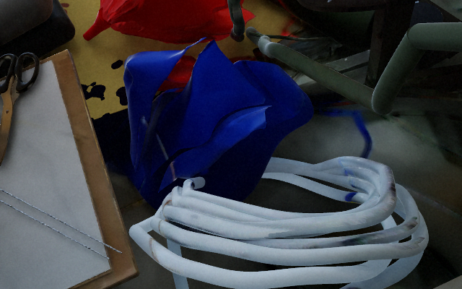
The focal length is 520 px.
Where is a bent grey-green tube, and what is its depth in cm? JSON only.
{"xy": [440, 31], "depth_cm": 40.3}
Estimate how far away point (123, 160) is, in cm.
99.6
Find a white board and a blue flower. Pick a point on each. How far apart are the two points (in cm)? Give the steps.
White board: at (42, 132), depth ≈ 70.3 cm
Blue flower: at (213, 123), depth ≈ 81.6 cm
Gap across the image ≈ 22.7 cm
Depth gap = 81.6 − 70.3 = 11.3 cm
Straight-line distance = √(gap across the image² + depth gap²) = √(22.7² + 11.3²) = 25.4 cm
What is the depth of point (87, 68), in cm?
112.2
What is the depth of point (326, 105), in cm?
97.8
